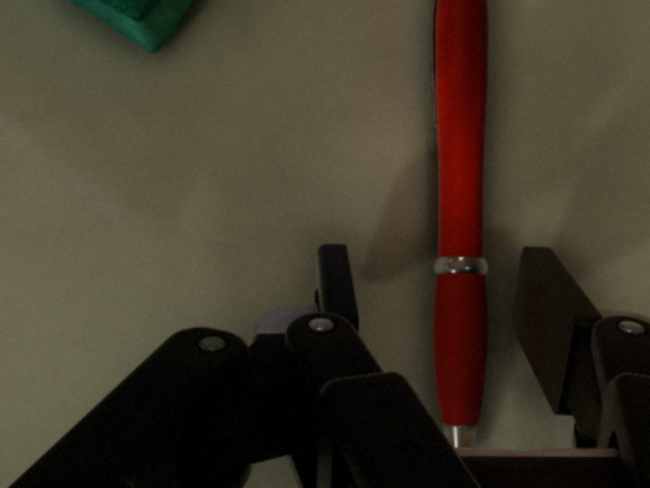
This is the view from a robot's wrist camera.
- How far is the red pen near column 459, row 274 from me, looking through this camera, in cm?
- Roughly 17.2 centimetres from the viewpoint.
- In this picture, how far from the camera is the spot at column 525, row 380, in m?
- The camera is 0.182 metres from the spot at column 525, row 380.
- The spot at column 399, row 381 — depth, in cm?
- Roughly 10.1 centimetres from the viewpoint.
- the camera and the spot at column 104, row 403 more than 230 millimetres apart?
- no
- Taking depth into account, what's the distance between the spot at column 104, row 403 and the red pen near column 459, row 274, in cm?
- roughly 9.5 centimetres
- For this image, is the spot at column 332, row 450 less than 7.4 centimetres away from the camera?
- no
